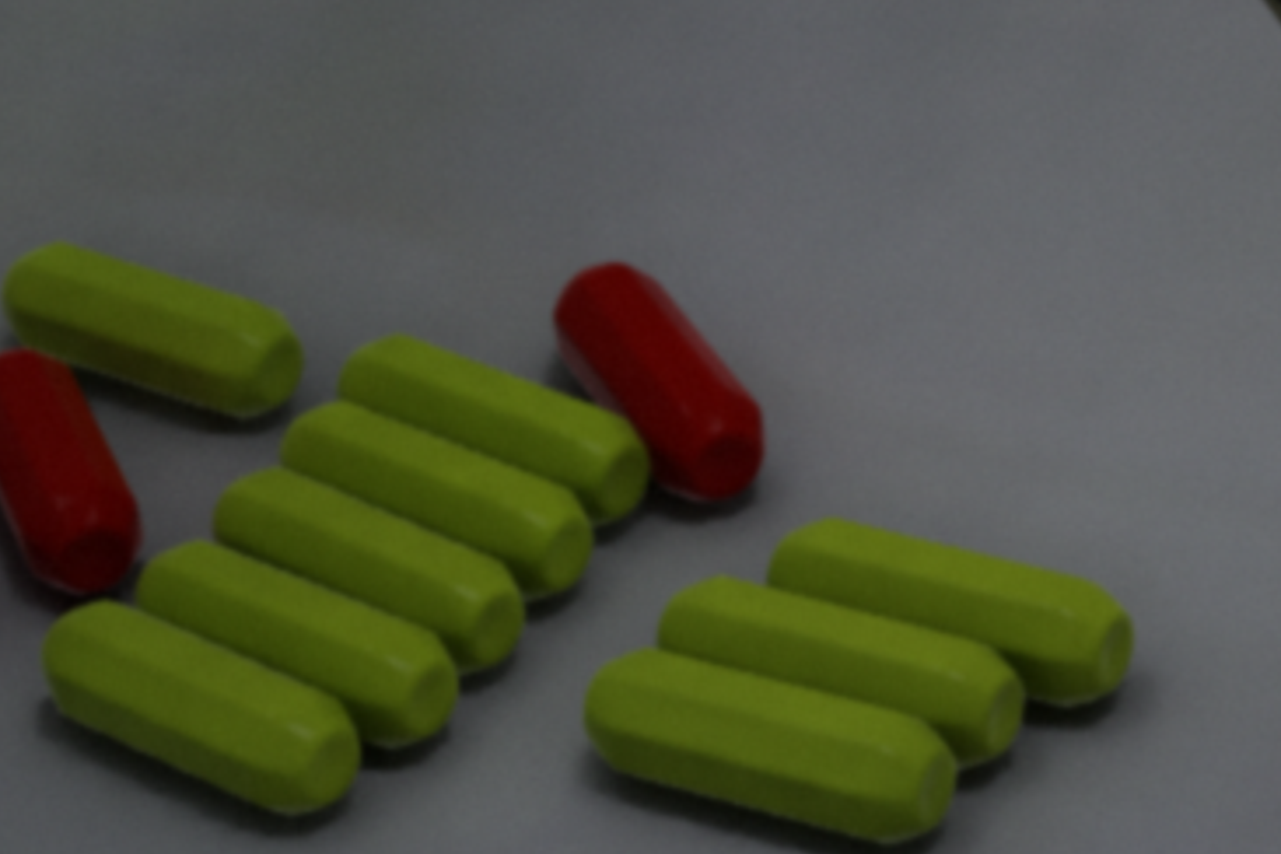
1. The yellow-green stick at x=677, y=722 less wide than 30 millimetres?
A: No
B: Yes
B
2. Give an estimate of the overall length of the yellow-green stick at x=677, y=722.
A: 23 millimetres
B: 35 millimetres
C: 53 millimetres
C
